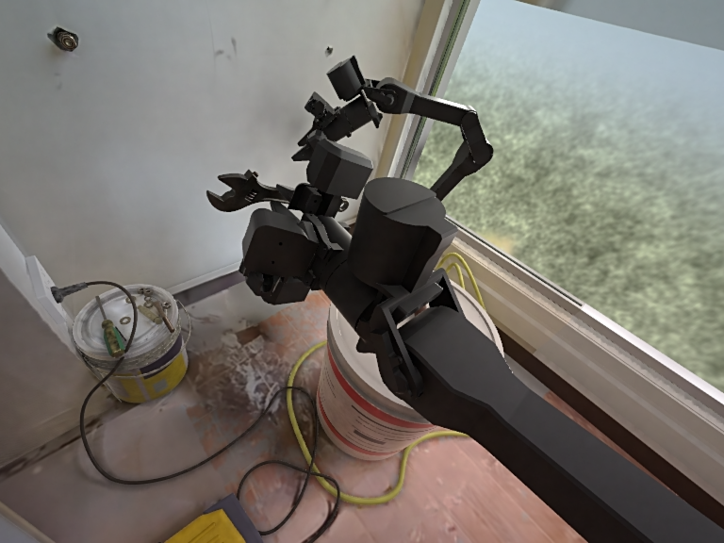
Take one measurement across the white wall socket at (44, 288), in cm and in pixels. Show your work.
Actual span ~ 12.9 cm
Opposite edges: (33, 255), (56, 324)
Span in the image = sqrt((56 - 33)**2 + (324 - 255)**2) = 73 px
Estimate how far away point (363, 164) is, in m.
0.274
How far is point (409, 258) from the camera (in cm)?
19.8
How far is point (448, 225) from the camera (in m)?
0.185
